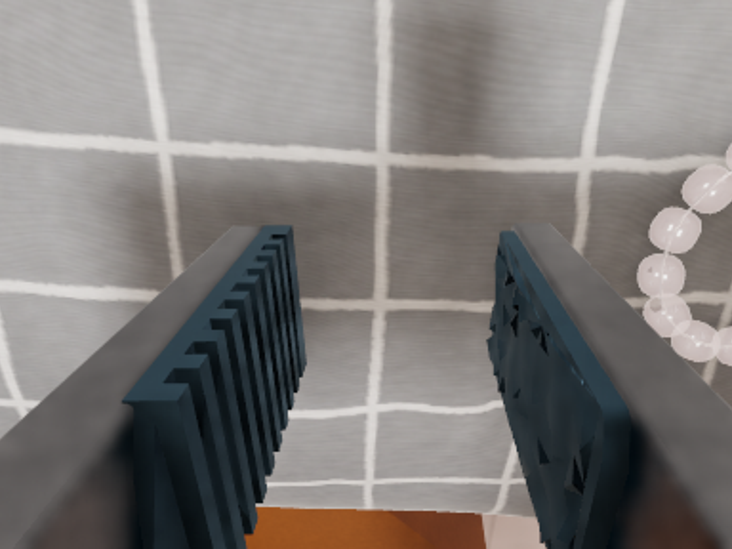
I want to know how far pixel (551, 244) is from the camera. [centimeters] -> ~6.2 cm
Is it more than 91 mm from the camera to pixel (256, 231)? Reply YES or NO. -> NO
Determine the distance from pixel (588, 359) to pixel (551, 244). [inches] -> ~1.0 in
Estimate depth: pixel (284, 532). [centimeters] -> ~56.3 cm
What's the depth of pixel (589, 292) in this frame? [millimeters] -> ~49 mm
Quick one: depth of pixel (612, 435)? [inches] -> ~1.3 in
